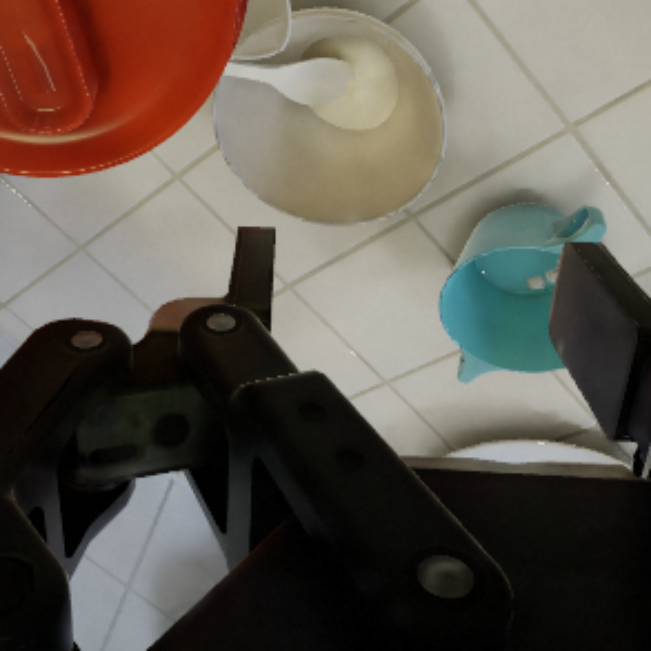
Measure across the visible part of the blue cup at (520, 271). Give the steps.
Physical size ≈ 10.4 cm
Endpoints: (491, 370), (540, 204)
Size in pixels = √((540 − 491)² + (370 − 204)²) = 173 px
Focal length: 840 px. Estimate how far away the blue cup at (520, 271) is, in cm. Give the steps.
Distance from the camera = focal length × physical size / size in pixels = 840 × 10.4 / 173 = 50.5 cm
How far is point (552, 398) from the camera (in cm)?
60.9
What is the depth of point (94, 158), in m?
0.256
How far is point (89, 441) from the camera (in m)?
0.116
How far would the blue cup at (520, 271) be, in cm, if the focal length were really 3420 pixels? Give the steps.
Distance from the camera = focal length × physical size / size in pixels = 3420 × 10.4 / 173 = 205.6 cm
